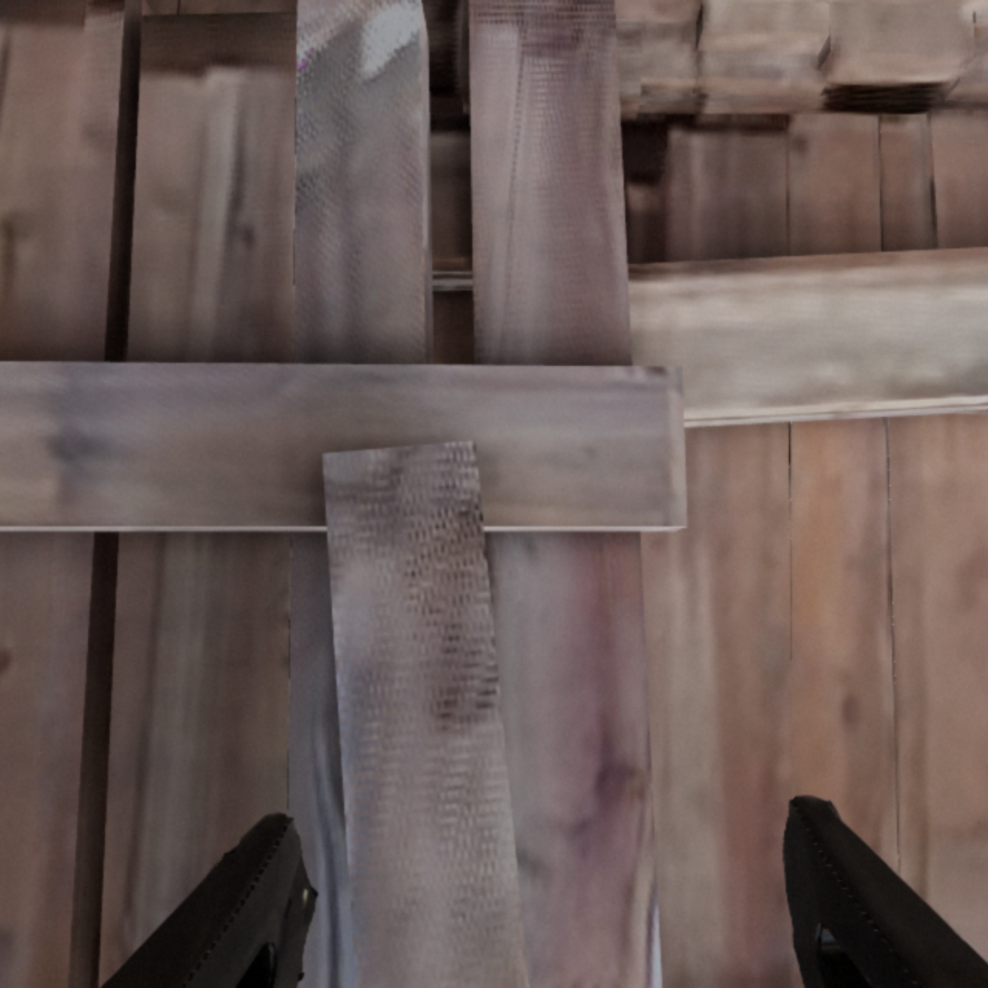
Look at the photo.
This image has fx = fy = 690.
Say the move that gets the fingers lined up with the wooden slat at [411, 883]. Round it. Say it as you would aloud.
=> One inch left, then three inches down.
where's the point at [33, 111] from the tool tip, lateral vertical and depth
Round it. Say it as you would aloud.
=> Seven inches left, then four inches up, then nine inches forward.
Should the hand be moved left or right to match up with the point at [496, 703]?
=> Left.
